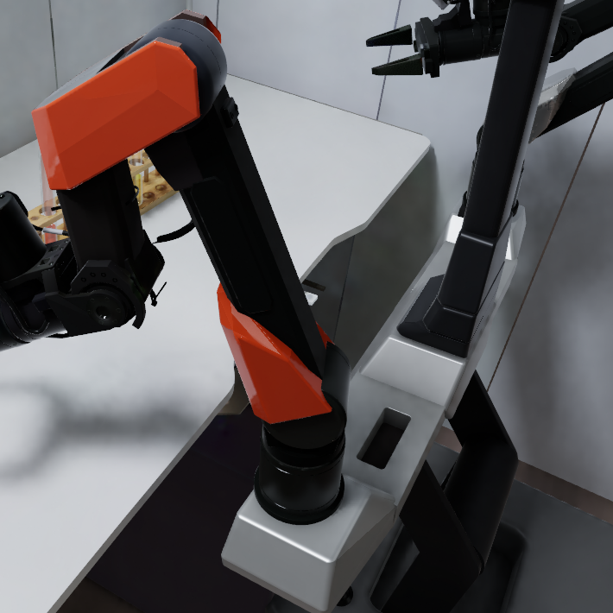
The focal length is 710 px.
**Question:** Depth to the point at 348,308, please. Measure in meters. Digits only.
**Answer:** 1.76

**Question:** Please report the distance between the lens and the point at 505,593. Measure in meters. Digits only.
**Answer:** 1.30

**Question:** I'm trying to tell which is farther from the camera, the point at 169,66 or the point at 592,428.
**Answer:** point at 592,428

